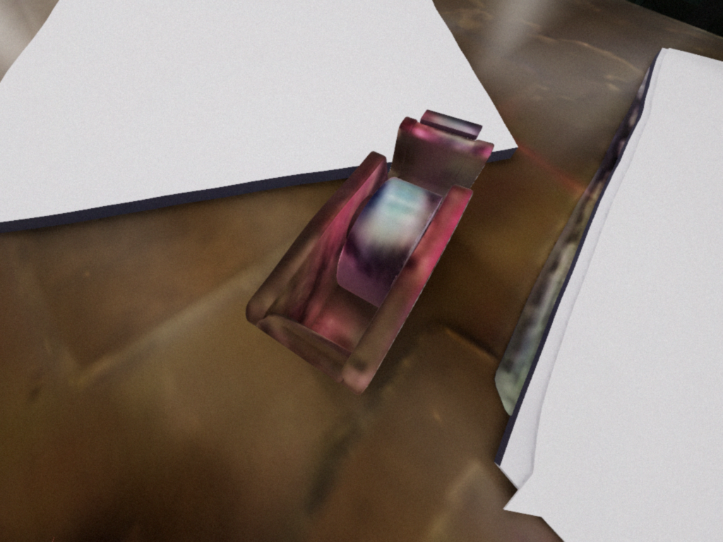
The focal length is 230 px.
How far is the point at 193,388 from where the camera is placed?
0.442ft

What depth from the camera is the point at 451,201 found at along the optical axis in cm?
9.1

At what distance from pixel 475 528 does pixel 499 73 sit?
369 millimetres

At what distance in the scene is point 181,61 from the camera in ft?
0.786

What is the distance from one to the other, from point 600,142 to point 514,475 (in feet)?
0.886

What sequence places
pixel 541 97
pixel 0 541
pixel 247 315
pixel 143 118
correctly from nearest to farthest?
pixel 247 315 → pixel 0 541 → pixel 143 118 → pixel 541 97

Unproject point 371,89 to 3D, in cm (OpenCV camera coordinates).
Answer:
(1.0, -17.1, 21.8)

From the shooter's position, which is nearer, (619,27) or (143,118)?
(143,118)

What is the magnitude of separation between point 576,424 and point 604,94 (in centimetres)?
30.7

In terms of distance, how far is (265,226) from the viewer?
0.577ft

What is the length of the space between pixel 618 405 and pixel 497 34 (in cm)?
38.1

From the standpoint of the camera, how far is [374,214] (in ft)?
0.274

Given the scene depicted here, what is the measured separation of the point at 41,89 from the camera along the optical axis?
0.225 meters

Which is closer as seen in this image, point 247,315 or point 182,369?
point 247,315

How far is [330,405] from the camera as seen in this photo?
0.429ft

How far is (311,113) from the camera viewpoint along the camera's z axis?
20.7cm

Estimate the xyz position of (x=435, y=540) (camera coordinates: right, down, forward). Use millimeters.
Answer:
(35, 127, 109)

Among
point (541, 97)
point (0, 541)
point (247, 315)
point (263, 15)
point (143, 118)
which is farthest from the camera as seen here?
point (263, 15)

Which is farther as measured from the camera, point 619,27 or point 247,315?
point 619,27

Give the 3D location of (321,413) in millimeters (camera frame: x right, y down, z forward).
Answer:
(-22, 80, 129)

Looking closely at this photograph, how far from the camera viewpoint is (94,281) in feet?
0.528

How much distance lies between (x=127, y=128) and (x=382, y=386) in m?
0.297

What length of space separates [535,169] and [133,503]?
1.109 ft
